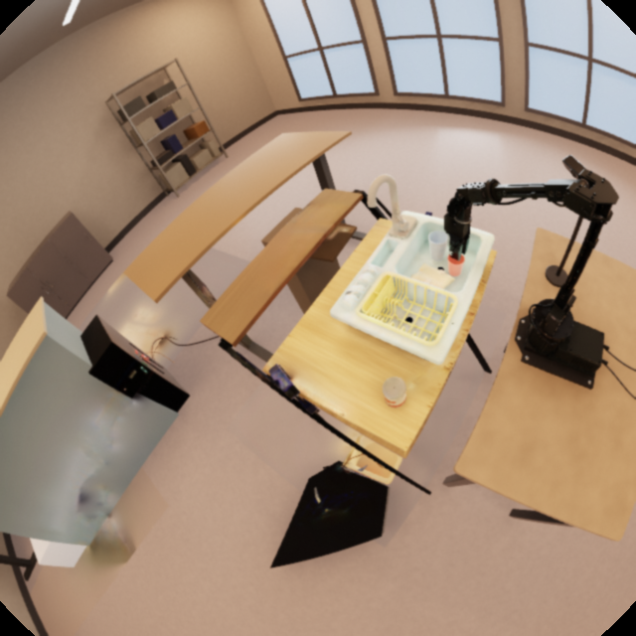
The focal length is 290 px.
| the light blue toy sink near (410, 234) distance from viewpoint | 702 mm |
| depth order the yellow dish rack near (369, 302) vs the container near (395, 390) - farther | the yellow dish rack |
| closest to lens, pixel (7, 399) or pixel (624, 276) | pixel (624, 276) |
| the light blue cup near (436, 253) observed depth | 678 mm |
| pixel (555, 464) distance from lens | 400 mm |
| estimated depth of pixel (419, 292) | 624 mm |
